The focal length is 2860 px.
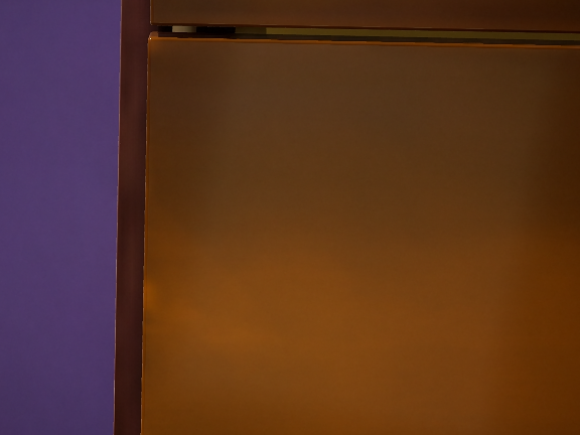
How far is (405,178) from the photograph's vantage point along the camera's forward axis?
85.7cm

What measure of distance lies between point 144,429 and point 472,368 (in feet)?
0.334

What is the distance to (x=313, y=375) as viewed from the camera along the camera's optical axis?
0.868m

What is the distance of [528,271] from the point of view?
86.3 centimetres

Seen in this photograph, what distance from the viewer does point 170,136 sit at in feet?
2.803

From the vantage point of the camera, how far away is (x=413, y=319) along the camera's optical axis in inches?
34.06

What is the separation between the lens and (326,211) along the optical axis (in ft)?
2.818

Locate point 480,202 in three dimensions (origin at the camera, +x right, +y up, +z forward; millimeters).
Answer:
(57, 4, 859)

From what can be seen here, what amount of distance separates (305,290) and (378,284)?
0.022 m

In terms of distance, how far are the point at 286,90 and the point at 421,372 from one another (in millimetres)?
96

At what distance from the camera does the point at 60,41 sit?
1.280 meters

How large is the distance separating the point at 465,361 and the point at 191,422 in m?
0.085

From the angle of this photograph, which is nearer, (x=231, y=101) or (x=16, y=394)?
(x=231, y=101)

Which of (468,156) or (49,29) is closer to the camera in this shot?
(468,156)

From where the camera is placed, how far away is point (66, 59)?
4.204 ft

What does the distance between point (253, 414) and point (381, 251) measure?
0.209ft

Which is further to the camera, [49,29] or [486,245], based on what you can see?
[49,29]

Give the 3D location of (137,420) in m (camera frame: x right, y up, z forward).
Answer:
(-0.047, -0.063, 0.886)

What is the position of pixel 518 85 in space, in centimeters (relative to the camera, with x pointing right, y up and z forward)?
(6.8, 3.9, 85.2)

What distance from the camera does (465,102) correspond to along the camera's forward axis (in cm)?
85.3

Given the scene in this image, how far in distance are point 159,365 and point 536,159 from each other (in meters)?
0.130
